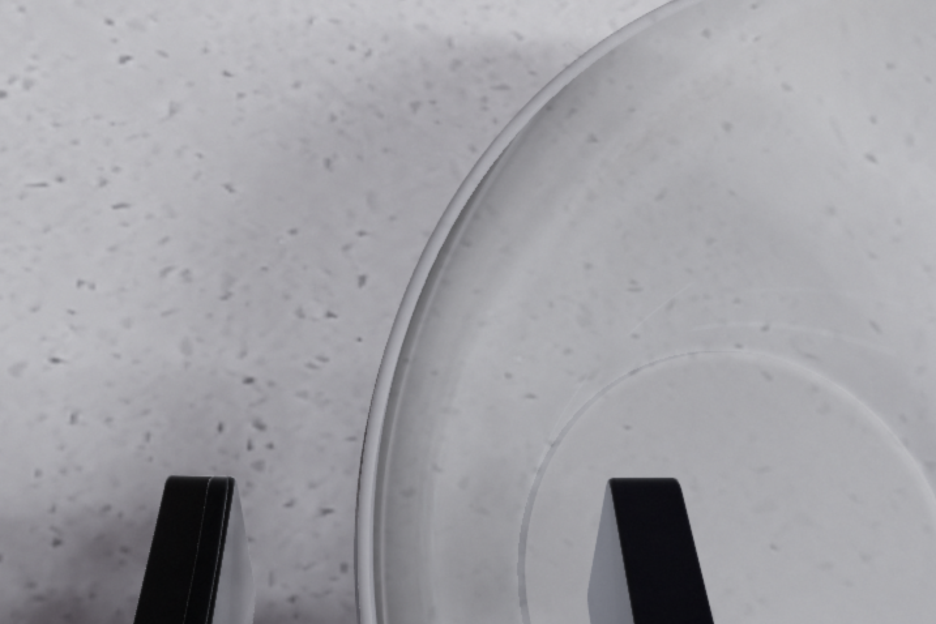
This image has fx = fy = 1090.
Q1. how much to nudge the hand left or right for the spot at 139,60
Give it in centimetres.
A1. left: 6.4

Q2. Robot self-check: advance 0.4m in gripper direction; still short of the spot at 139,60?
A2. No

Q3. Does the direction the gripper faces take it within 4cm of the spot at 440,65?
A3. Yes

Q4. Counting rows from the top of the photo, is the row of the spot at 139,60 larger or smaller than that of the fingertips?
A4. Smaller

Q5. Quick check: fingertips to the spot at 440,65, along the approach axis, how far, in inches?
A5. 6.6

